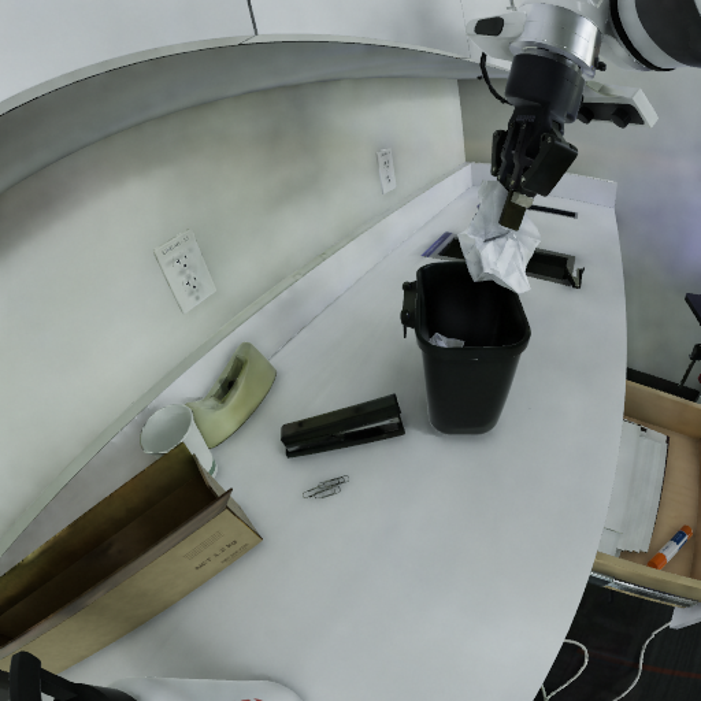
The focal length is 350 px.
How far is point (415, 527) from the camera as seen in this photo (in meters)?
0.362

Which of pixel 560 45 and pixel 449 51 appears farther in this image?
pixel 449 51

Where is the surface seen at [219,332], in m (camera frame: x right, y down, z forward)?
(-0.222, -0.031, 0.566)

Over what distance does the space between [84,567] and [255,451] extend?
0.298 m

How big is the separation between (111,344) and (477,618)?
0.565 meters

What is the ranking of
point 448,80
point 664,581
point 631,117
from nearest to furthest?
point 631,117 < point 664,581 < point 448,80

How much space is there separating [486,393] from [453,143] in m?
1.154

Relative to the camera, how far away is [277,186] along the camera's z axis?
582 mm

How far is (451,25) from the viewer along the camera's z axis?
321 millimetres

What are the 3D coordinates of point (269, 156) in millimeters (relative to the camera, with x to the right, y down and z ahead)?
(-144, -343, 544)

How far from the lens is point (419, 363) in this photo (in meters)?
0.566

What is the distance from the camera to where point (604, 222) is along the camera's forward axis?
887mm

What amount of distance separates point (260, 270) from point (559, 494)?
0.588 meters

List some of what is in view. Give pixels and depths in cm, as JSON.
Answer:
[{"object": "glue stick", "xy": [683, 533], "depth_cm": 32.5}, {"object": "brown cardboard box", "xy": [137, 582], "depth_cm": 26.3}, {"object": "white crumpled paper", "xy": [482, 237], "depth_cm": 33.8}, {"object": "tape dispenser", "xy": [245, 378], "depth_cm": 53.3}, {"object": "black stapler", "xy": [334, 429], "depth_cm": 44.8}]

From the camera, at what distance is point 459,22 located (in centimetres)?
33.6

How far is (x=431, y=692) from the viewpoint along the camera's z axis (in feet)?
0.704

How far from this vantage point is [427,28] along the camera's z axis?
28.3cm

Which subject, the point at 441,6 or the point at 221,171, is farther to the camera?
the point at 221,171
